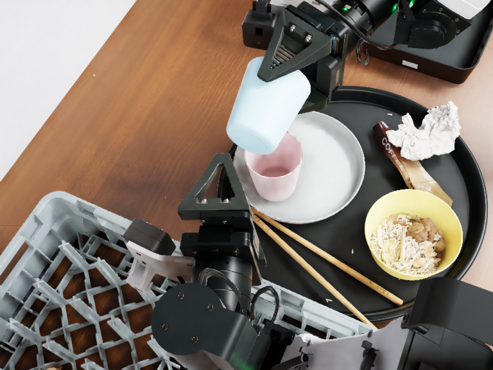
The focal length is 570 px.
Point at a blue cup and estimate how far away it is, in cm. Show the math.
Pixel: (268, 114)
Endpoints: (250, 152), (279, 77)
Size in pixels = √((279 − 250)² + (152 − 77)²) = 80 px
Actual size ≈ 8.6 cm
Depth = focal length × actual size ÷ size in pixels = 570 × 8.6 ÷ 80 = 61.3 cm
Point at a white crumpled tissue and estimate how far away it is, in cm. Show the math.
Pixel: (442, 129)
Endpoints: (392, 143), (458, 124)
Size in pixels = √((458 − 392)² + (143 − 124)²) = 69 px
Actual size ≈ 9.6 cm
Depth = focal length × actual size ÷ size in pixels = 570 × 9.6 ÷ 69 = 79.3 cm
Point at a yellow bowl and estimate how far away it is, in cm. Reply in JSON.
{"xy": [418, 207], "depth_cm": 75.8}
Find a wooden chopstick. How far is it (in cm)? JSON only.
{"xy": [296, 237], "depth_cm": 76.4}
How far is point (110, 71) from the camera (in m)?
0.948
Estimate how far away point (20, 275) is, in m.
0.734
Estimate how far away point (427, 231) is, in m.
0.750
